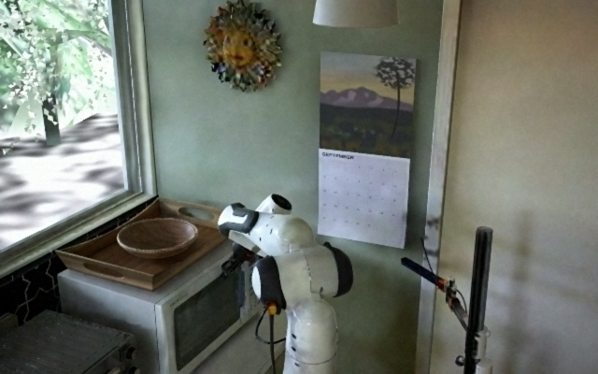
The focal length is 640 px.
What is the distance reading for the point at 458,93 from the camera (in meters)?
1.875

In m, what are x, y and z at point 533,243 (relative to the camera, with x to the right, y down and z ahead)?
(0.702, 0.169, 1.922)

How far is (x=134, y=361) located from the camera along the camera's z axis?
1.719m

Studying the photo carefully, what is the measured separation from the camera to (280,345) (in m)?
2.107

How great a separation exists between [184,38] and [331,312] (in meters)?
1.251

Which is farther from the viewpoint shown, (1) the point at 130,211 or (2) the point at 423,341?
(1) the point at 130,211

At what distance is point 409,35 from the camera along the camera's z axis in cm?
186.7

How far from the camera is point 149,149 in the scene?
94.67 inches

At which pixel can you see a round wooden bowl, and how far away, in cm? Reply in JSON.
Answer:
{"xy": [162, 238], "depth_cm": 210.6}

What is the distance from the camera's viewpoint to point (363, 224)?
211.0 centimetres

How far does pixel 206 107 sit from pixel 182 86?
0.116 metres

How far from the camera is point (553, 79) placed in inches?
69.08

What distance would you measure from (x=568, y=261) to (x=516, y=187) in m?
0.267

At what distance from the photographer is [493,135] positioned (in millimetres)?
1870

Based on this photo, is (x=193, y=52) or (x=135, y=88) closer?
(x=193, y=52)

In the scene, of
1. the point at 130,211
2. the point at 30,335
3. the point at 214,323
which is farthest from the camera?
the point at 130,211

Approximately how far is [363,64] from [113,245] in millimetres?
982

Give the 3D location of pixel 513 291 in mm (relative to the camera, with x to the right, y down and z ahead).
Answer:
(666, 323, 1997)
